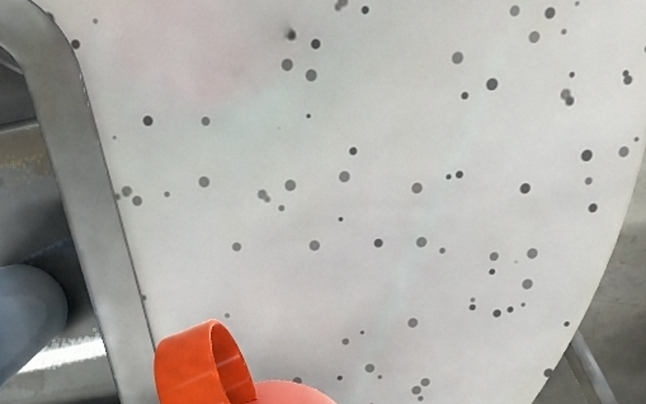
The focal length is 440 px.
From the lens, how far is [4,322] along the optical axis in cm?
13.3

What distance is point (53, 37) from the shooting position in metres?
0.121

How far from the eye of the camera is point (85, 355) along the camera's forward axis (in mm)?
186

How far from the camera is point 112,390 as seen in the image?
18.8cm

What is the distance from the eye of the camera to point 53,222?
0.183 metres
